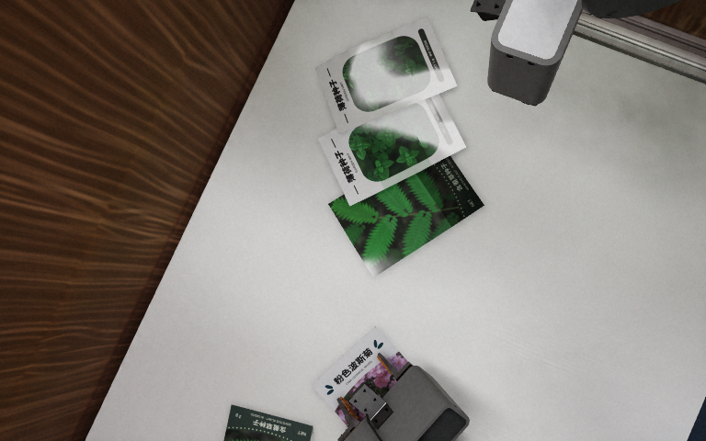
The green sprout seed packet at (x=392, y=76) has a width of 109 millimetres.
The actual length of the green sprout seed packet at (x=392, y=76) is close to 170 millimetres.
